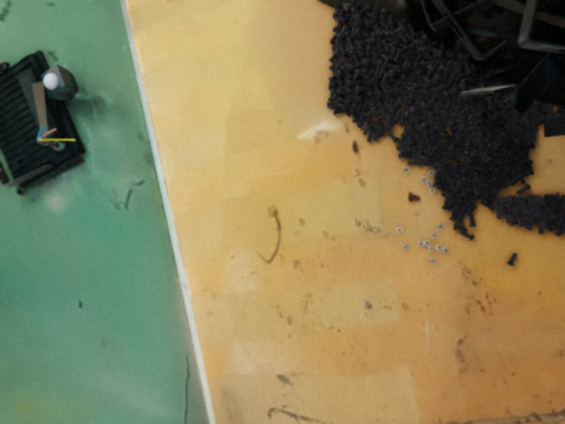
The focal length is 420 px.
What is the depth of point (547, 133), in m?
0.431
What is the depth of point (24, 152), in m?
0.652
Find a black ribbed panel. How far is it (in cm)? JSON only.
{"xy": [35, 112], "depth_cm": 63.3}
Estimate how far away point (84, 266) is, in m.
0.654
